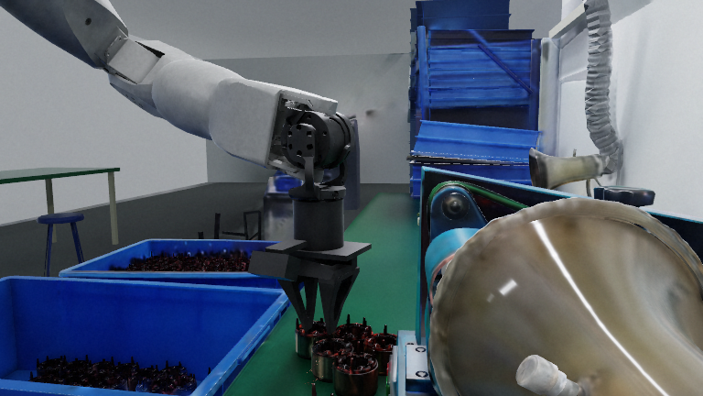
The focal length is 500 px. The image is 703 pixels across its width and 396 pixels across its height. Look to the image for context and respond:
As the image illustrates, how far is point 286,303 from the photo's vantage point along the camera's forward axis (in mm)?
799

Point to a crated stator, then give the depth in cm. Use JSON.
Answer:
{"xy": [77, 378], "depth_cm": 84.2}

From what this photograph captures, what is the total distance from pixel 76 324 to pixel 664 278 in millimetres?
932

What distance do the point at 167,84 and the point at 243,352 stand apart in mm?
373

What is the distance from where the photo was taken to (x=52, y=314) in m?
0.905

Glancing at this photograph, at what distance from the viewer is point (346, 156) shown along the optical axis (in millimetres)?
567

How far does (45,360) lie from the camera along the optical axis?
91.6 centimetres

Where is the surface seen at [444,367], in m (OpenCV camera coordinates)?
(0.062, 0.112, 0.328)

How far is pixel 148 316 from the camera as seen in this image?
0.877 m

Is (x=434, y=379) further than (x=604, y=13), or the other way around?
(x=604, y=13)

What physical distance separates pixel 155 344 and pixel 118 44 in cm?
51.0

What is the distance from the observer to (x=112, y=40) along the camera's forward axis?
758 mm

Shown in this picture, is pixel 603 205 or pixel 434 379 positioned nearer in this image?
pixel 603 205

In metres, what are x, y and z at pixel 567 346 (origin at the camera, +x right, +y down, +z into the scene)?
(0.104, 0.071, 0.239)

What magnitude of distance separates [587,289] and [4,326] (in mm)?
1004

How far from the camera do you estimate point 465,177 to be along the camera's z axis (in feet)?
1.532

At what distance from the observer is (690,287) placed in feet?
1.008

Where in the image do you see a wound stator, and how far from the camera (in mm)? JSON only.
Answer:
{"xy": [349, 376], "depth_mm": 512}

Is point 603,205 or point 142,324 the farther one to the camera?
point 142,324
